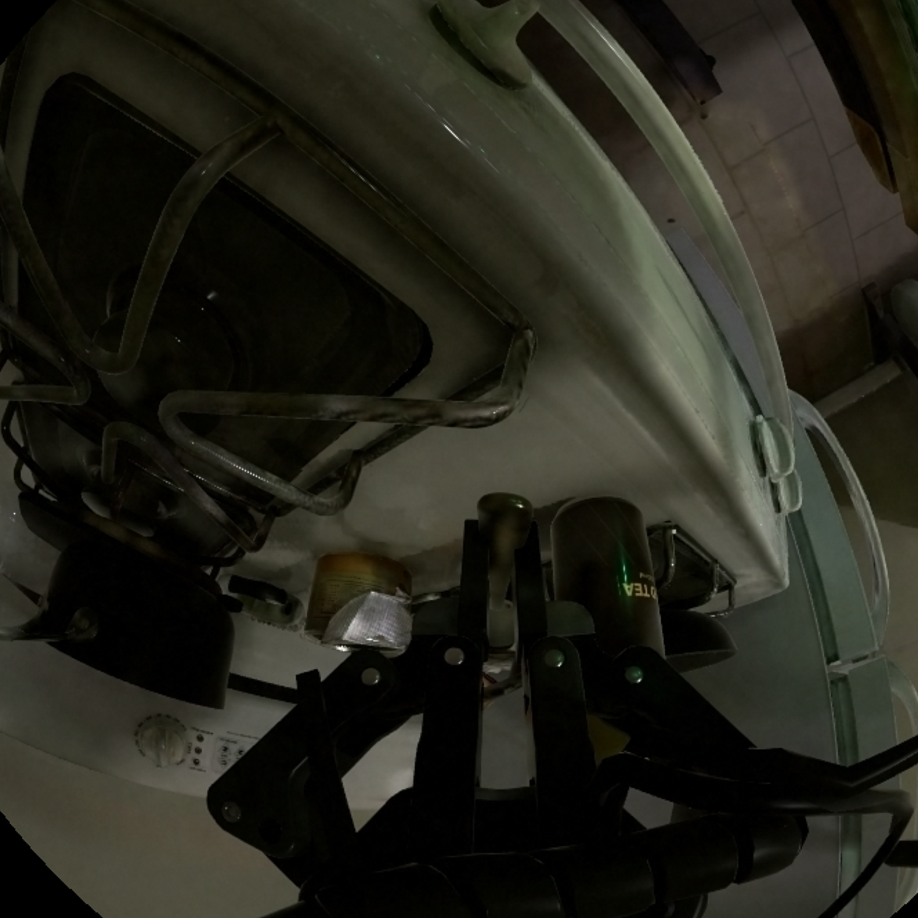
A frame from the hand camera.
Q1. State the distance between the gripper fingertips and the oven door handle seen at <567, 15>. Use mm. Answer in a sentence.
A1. The gap between the jaw tips and the oven door handle seen at <567, 15> is about 241 millimetres.

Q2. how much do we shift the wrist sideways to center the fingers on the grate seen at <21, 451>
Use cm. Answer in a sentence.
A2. Measured left/right from the fingertips, the grate seen at <21, 451> sits 30.9 centimetres to the left.

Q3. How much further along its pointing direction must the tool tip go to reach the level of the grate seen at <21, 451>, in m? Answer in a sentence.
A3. The forward offset of the grate seen at <21, 451> from the gripper's fingertips along the gripper's pointing direction is 0.032 metres.

